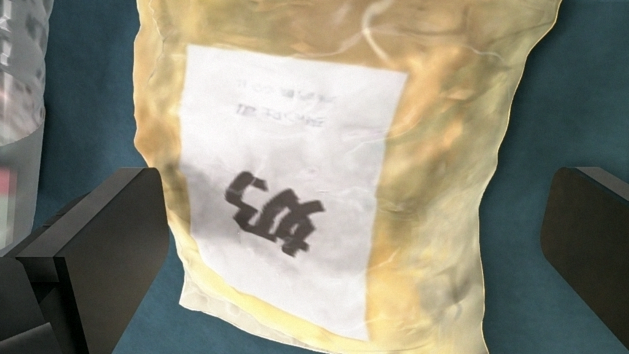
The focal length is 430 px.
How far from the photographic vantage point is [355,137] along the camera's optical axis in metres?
0.080

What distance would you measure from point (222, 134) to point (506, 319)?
96 millimetres

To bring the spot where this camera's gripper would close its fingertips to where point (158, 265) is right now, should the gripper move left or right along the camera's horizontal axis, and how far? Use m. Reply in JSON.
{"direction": "left", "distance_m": 0.043}

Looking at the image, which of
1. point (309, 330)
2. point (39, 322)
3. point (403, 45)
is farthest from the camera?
point (309, 330)

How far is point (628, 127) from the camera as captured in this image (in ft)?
0.316

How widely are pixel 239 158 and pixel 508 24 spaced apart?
0.191 ft

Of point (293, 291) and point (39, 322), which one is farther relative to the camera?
point (293, 291)

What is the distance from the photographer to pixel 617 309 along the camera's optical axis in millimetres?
74

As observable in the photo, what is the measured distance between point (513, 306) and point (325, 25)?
0.310 ft

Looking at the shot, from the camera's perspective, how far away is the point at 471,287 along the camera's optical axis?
0.333 feet

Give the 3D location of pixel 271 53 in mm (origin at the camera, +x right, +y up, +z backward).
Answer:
(-8, 23, -80)

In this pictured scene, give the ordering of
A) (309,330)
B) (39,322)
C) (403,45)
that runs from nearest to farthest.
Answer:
1. (39,322)
2. (403,45)
3. (309,330)

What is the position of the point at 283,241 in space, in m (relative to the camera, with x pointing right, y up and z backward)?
(-0.007, -0.014, -0.091)

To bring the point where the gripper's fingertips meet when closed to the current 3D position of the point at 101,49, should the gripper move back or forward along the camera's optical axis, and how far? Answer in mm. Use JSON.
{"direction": "forward", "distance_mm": 46}

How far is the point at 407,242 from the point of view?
88 millimetres

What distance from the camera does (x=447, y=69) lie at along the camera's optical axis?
78mm

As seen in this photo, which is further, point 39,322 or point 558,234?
point 558,234

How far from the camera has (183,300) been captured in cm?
15.5

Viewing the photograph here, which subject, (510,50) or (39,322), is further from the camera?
(510,50)

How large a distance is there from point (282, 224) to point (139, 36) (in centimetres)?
5.5

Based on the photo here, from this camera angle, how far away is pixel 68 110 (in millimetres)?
163

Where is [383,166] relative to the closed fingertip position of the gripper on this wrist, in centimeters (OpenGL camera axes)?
(0.4, 0.7, 1.8)

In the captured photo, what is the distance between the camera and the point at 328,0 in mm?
78

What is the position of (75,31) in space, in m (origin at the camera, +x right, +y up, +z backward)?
(-0.083, 0.050, -0.149)

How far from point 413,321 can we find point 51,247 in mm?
70

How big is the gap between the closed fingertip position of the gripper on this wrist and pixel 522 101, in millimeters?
46

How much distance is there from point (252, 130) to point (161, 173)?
0.030 meters
